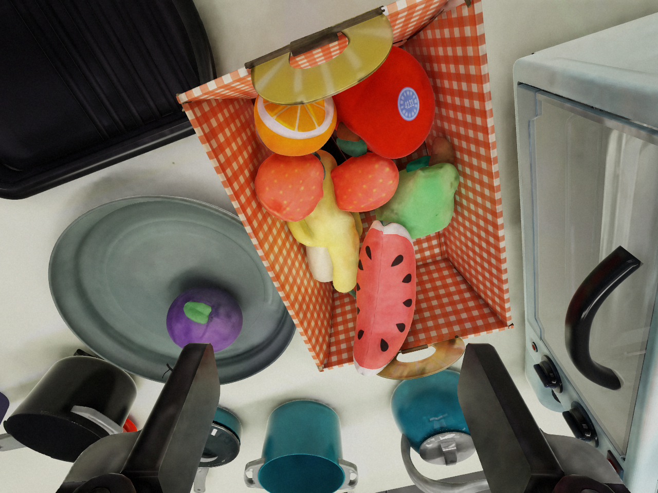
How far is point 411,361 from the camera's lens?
49.5 centimetres

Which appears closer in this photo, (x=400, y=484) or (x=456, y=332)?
(x=456, y=332)

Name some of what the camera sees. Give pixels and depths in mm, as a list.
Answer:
- purple toy fruit (216, 321): 374 mm
- teal pot (291, 468): 549 mm
- plush strawberry (350, 179): 288 mm
- watermelon toy (389, 291): 312 mm

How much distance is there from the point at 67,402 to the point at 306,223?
33.4 centimetres

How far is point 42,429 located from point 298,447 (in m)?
0.315

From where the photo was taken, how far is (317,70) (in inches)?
8.04

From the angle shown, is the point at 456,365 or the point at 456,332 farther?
the point at 456,365

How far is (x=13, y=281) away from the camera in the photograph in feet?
1.371

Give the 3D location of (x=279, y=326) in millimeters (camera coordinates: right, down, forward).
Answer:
(-57, 94, 439)

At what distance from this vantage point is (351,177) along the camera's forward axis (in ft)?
0.942

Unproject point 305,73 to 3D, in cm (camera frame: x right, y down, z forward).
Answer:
(-1.3, -9.5, 20.6)

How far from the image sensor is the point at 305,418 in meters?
0.501

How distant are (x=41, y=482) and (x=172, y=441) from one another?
80.3 cm

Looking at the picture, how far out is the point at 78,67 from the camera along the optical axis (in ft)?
0.995

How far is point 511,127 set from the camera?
1.107ft

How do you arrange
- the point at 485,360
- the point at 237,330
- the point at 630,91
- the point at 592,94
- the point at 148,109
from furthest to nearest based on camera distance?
the point at 237,330 → the point at 148,109 → the point at 592,94 → the point at 630,91 → the point at 485,360

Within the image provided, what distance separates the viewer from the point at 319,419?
19.89 inches

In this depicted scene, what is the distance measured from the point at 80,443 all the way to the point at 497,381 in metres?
0.567
